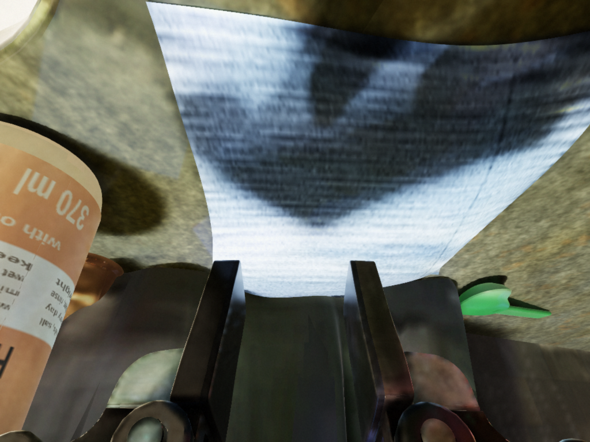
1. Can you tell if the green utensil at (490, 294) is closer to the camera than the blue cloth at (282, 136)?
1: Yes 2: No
2
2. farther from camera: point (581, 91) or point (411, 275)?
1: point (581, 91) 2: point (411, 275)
2
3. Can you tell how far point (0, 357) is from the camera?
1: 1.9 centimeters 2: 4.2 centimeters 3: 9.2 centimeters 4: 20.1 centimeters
3
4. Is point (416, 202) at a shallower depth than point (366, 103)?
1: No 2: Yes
1
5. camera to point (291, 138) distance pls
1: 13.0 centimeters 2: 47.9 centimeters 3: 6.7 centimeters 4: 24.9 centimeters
1
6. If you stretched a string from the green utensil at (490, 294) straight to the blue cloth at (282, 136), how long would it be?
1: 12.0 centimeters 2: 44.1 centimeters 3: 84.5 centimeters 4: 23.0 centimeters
4
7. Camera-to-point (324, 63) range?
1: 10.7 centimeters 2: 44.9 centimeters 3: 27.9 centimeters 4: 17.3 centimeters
1
